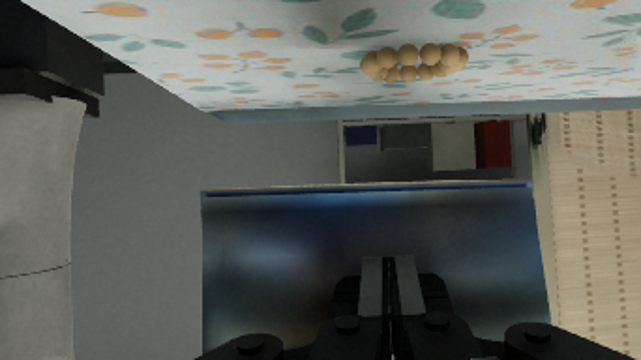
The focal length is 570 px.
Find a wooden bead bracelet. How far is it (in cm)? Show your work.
Pixel: (388, 59)
Edge pixels: (359, 62), (466, 62)
Apparent size = 466 − 359 = 107 px
Physical size ≈ 7.3 cm
Distance from the camera = focal length × physical size ÷ apparent size = 570 × 7.3 ÷ 107 = 38.9 cm
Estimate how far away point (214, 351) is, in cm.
10.6
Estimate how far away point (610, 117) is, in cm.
113.7
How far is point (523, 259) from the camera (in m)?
0.15
